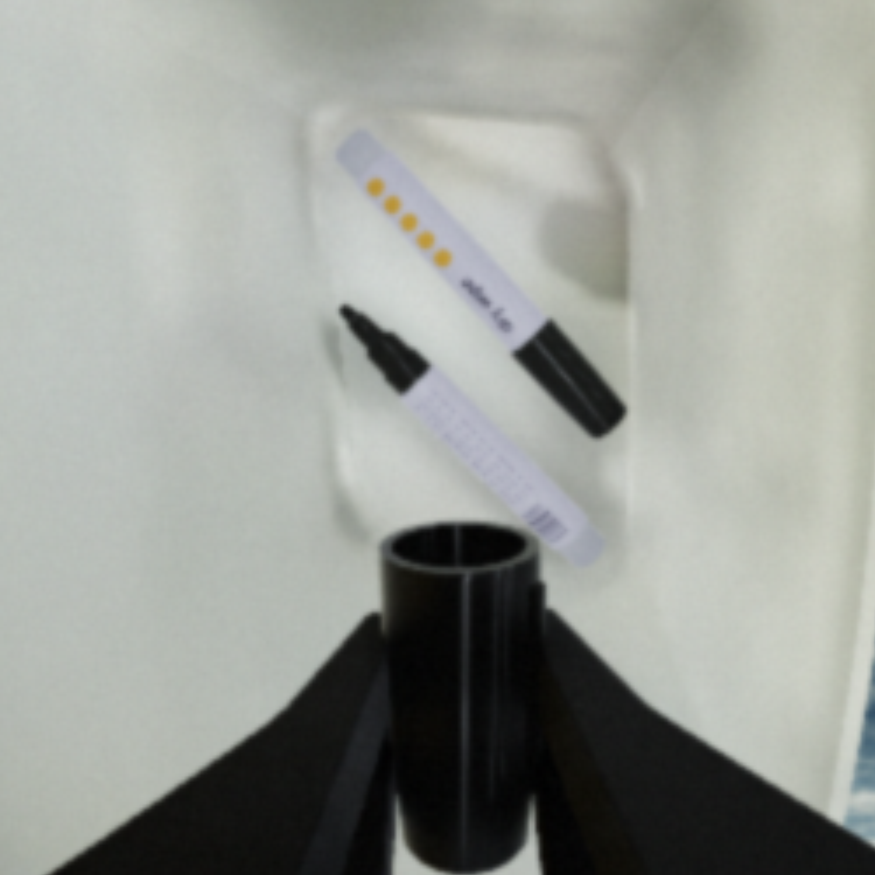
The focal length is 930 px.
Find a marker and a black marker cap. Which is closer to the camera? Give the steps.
Marker: at (509, 460), depth ≈ 30.5 cm
Black marker cap: at (442, 631), depth ≈ 9.5 cm
Comparison: 9.5 < 30.5
Closer to the camera: black marker cap
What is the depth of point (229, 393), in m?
0.237
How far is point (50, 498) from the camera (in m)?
0.164
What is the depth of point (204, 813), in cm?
6.0
